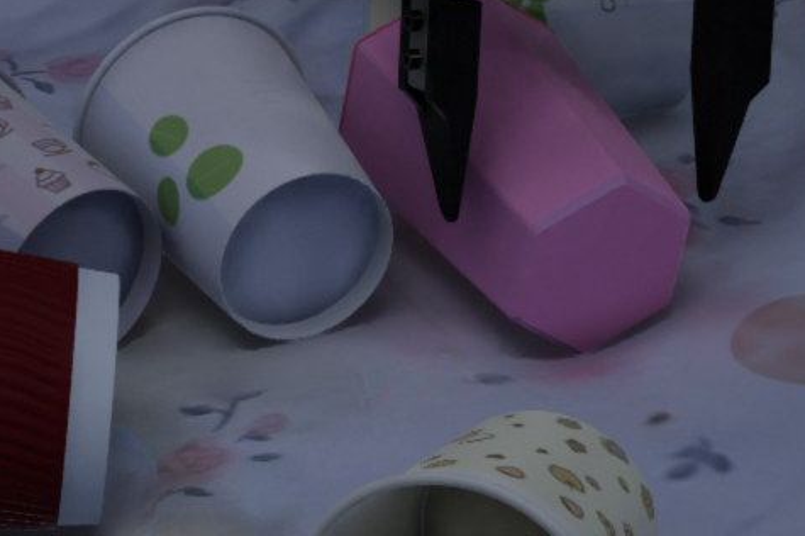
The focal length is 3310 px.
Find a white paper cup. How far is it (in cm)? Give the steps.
Location: (317, 238)
Edges: (134, 32), (355, 311)
Apparent span = √((355 − 134)² + (311 − 32)²) = 356 px
Actual span ≈ 10.0 cm
Distance from the camera = focal length × actual span / apparent span = 3310 × 10.0 / 356 = 93.0 cm
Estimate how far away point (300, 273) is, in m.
0.882
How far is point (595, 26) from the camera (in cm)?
96.4
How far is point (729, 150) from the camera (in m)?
0.887
